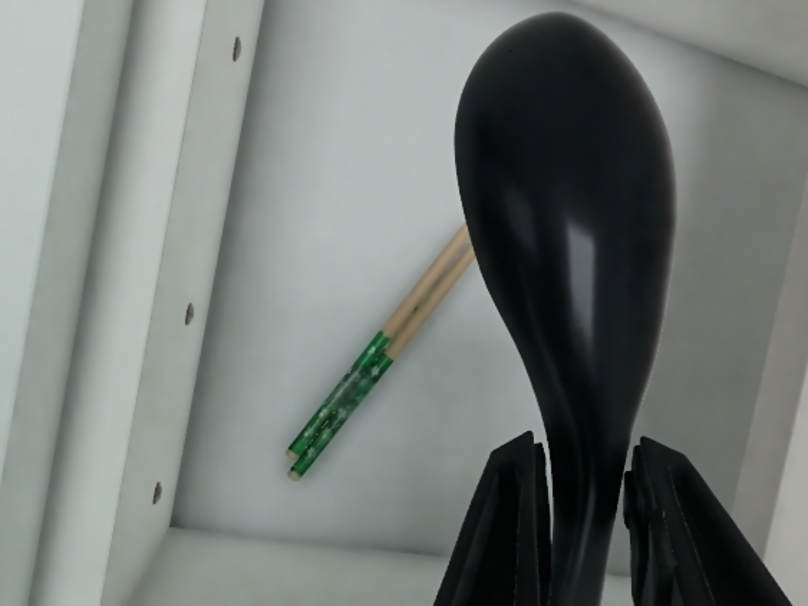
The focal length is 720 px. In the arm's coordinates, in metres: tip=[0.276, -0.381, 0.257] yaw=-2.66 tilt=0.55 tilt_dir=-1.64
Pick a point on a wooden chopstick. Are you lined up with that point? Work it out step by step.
Wooden chopstick: pixel (348, 388)
Going straight down, the gripper lands at: (395, 353)
Gap right in the image ~ -0.022 m
Gap up in the image ~ -0.016 m
Image right, in the arm's axes = (cos(yaw), sin(yaw)) = (cos(-2.66), sin(-2.66)) = (-0.886, -0.463)
Image up, in the arm's axes = (-sin(yaw), cos(yaw)) = (0.463, -0.886)
Move = gap right * image right + gap up * image up = -0.022 * (-0.886, -0.463) + (-0.016) * (0.463, -0.886) = (0.012, 0.024) m
New position = tip + move = (0.276, -0.381) + (0.012, 0.024) = (0.288, -0.357) m
Distance to move = sqrt(0.012**2 + 0.024**2) = 0.027 m
Lined up (within 0.02 m)? 0.027 >= 0.02, so no
